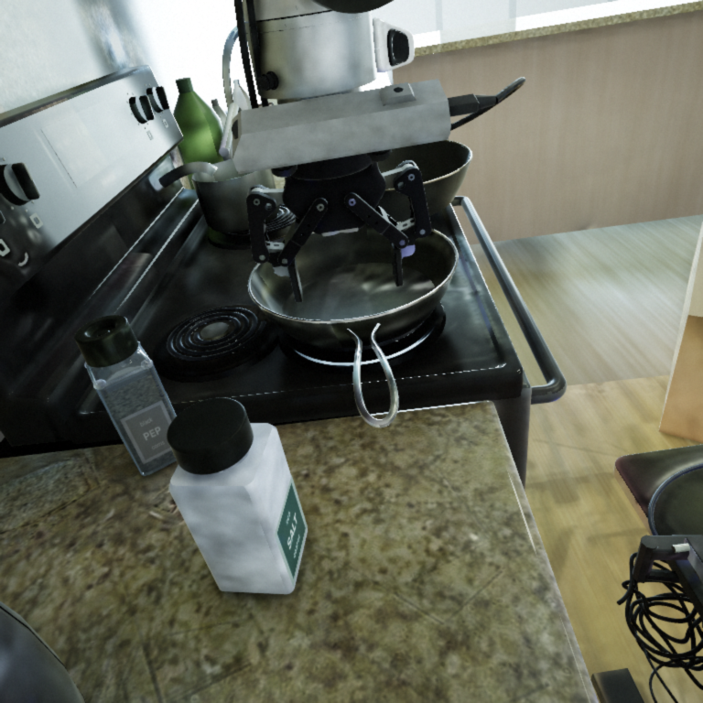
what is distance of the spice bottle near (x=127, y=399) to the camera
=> 53 cm
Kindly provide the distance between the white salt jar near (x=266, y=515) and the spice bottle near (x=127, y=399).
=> 23 cm
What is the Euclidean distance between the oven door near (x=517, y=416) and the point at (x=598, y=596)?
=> 92 cm
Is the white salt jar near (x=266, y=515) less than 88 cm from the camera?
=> Yes
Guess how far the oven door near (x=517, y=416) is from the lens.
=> 63 cm
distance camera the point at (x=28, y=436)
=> 64 cm
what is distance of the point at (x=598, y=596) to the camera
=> 128 cm
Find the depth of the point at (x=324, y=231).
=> 44 cm
